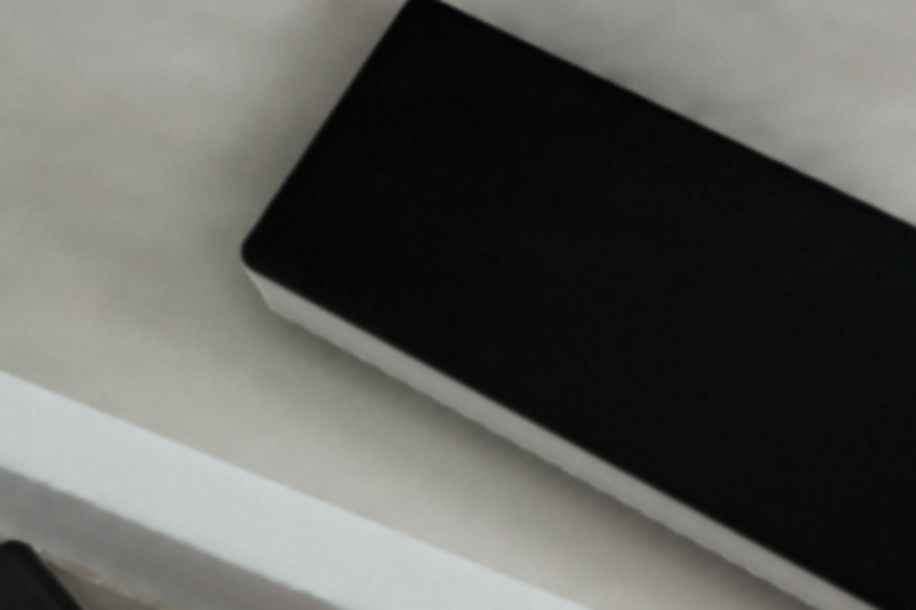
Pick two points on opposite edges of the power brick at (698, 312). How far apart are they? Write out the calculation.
True span ≈ 6.6 cm
Edges: (612, 495), (772, 157)
Span in pixels = √((772 − 612)² + (495 − 157)²) = 374 px
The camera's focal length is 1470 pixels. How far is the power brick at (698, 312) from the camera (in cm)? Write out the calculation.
Depth = focal length × true span / span in pixels = 1470 × 6.6 / 374 = 25.9 cm
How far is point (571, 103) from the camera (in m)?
0.269
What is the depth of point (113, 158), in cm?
30.4
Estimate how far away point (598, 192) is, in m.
0.262
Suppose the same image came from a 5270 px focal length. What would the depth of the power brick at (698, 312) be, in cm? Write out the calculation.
Depth = focal length × true span / span in pixels = 5270 × 6.6 / 374 = 93.0 cm
